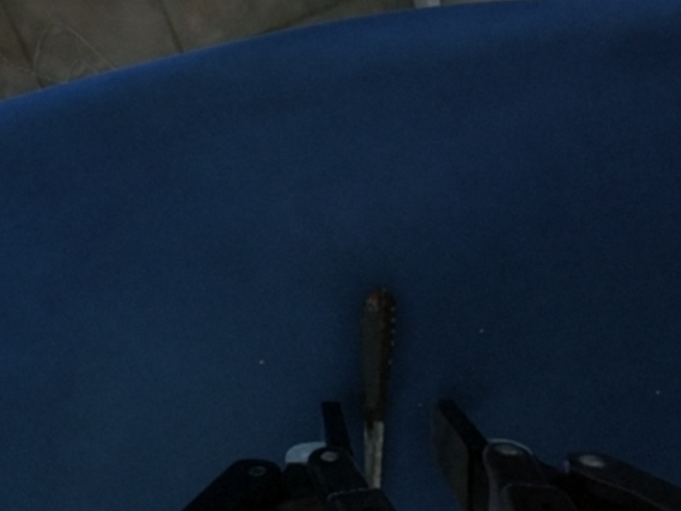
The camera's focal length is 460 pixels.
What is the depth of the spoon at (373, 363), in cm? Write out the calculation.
Actual size ≈ 6.6 cm
Endpoints: (364, 460), (381, 288)
Apparent size = √((381 - 364)² + (460 - 288)²) = 173 px
Depth = focal length · actual size / apparent size = 460 · 6.6 / 173 = 17.5 cm
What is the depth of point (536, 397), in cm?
17.9
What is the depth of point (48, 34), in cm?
98.7
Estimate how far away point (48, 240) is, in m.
0.162
